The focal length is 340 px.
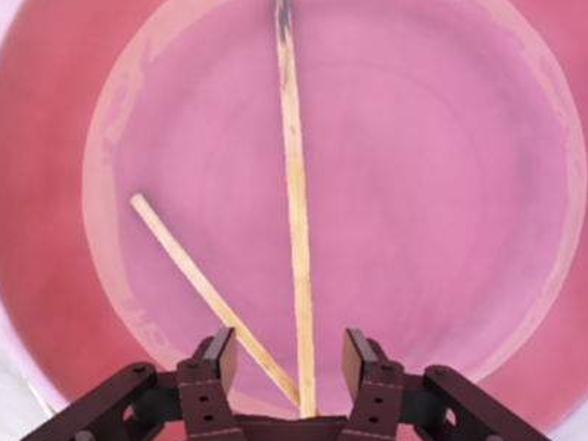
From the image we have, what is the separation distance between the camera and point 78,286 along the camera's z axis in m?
0.206

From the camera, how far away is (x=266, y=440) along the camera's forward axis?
0.225 feet

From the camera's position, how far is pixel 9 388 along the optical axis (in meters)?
0.353

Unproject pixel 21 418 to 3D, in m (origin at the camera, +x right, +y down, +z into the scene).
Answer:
(-0.473, 0.322, 0.379)

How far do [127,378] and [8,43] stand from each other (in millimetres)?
154

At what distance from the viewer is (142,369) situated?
0.097 m

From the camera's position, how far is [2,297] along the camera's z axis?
14.4 cm

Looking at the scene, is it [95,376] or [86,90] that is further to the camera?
[95,376]

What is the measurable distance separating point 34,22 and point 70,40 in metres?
0.027

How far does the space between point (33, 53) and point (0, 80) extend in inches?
0.80

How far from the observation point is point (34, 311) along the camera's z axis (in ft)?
0.548

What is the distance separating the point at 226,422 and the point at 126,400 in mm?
37

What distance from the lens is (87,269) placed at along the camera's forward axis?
216 mm

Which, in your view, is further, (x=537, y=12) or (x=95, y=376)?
(x=95, y=376)

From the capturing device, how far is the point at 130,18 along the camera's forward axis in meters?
0.157

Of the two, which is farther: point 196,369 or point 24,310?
point 24,310

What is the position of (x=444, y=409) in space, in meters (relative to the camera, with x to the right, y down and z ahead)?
(0.052, 0.062, 0.095)
